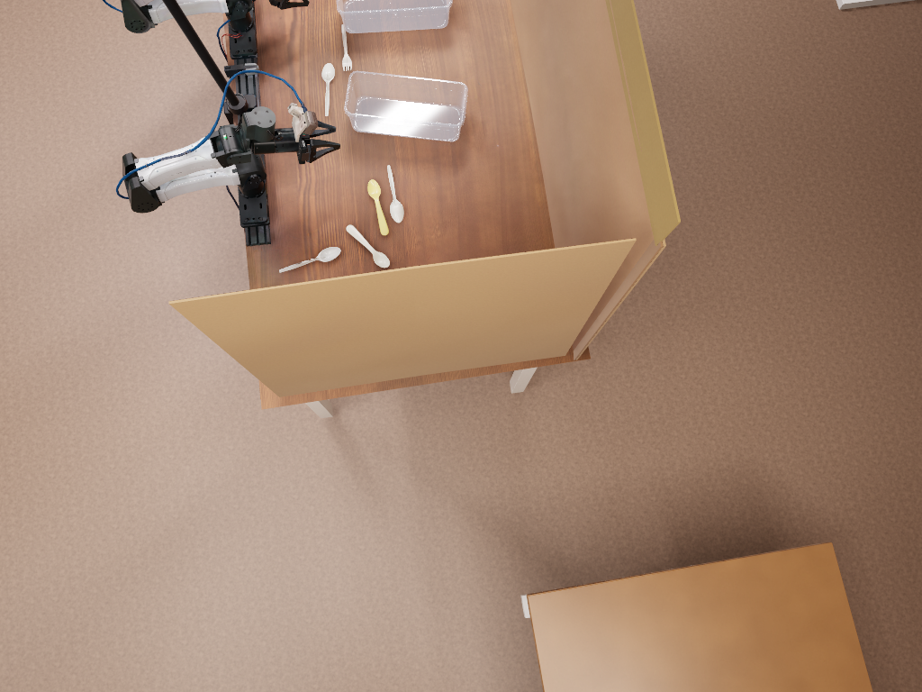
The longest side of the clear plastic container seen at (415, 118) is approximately 1.1 ft.
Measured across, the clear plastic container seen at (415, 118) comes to 0.5 ft.
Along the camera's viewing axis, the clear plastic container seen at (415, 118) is 6.7 ft out.
